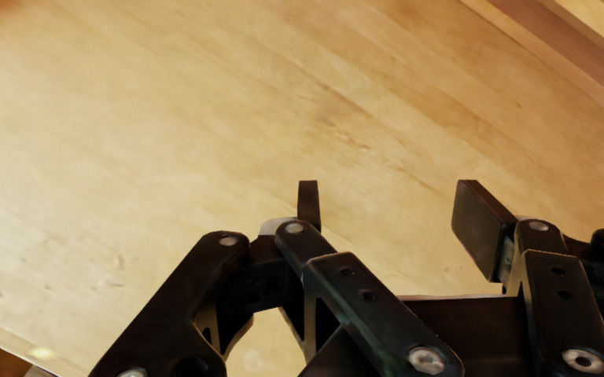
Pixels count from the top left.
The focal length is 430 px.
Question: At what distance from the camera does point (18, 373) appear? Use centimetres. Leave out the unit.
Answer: 48.6

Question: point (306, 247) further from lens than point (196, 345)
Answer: Yes.

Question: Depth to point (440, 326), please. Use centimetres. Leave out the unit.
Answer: 8.6

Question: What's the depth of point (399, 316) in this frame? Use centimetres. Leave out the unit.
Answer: 7.9

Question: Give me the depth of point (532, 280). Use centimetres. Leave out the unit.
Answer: 9.0

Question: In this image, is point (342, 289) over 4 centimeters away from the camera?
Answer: Yes.

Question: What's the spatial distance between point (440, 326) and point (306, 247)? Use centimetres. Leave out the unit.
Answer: 3.7

